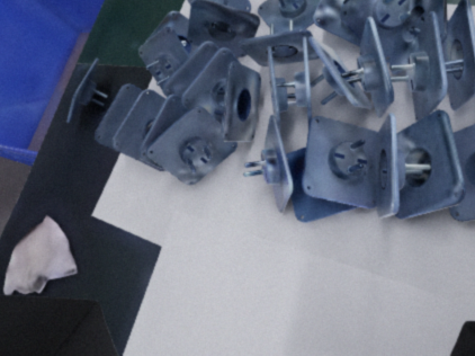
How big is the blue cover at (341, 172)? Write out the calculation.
True size ≈ 6.4 cm
Opposite edges: (338, 201), (348, 124)
Size in the image = √((348 − 338)² + (201 − 124)²) = 78 px
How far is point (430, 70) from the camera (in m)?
0.248
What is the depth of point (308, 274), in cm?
27.8
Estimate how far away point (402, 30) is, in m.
0.295
